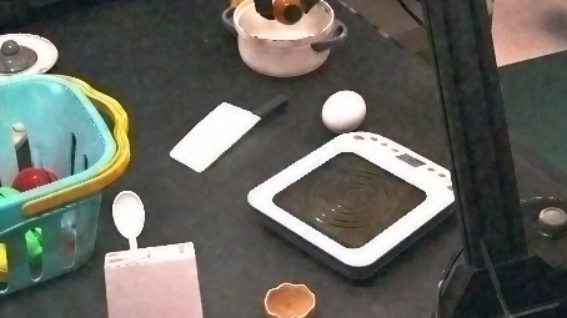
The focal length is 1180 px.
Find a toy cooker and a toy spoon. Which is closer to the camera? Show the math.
Toy cooker: at (365, 178), depth ≈ 116.2 cm
Toy spoon: at (123, 208), depth ≈ 96.8 cm
Compare the depths: 96.8 < 116.2
Answer: toy spoon
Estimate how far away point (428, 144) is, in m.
1.272
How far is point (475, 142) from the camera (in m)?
0.790
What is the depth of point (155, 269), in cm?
90.6
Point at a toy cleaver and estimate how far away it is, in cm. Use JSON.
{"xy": [214, 137], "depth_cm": 125.6}
